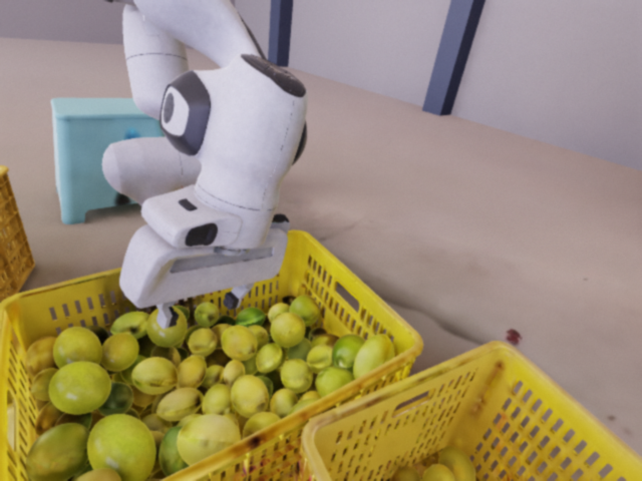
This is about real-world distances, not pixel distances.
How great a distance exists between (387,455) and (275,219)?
15.07 inches

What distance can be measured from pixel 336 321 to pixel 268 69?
1.580 ft

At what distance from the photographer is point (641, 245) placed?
1545 mm

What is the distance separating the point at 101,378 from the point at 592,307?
1275 millimetres

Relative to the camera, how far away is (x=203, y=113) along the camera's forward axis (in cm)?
35.7

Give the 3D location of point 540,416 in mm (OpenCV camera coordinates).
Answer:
(299, 240, 502)

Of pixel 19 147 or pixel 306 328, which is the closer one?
pixel 306 328

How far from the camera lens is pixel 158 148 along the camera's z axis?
2.269 ft

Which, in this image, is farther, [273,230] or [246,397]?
[246,397]

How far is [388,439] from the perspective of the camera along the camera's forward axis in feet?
1.667

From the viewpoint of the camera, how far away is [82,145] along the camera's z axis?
1063 mm

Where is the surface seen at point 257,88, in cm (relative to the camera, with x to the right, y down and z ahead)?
(-5.6, -13.3, 32.2)

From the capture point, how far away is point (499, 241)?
1406mm

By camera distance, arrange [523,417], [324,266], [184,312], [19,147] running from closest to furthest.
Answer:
[523,417] → [184,312] → [324,266] → [19,147]

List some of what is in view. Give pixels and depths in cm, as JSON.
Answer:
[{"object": "lemon", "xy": [245, 404], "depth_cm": 50.5}, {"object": "yellow plastic crate", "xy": [506, 366], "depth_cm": 54.0}]

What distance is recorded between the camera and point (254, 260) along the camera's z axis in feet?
1.475

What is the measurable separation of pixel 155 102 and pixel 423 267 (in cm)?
87.8

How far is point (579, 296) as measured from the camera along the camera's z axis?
1.155 m
